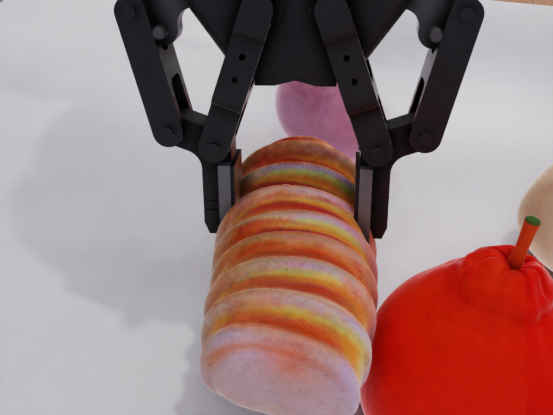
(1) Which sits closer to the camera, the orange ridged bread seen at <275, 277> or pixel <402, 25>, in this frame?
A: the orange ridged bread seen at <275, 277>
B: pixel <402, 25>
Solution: A
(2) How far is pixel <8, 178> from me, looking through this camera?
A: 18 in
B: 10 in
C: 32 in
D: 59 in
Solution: A
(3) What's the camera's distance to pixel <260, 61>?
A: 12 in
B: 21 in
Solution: A
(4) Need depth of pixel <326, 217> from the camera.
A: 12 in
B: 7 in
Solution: A
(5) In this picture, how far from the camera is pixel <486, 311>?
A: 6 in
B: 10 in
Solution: B
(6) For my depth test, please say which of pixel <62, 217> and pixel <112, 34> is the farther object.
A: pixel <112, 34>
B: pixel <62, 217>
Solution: A
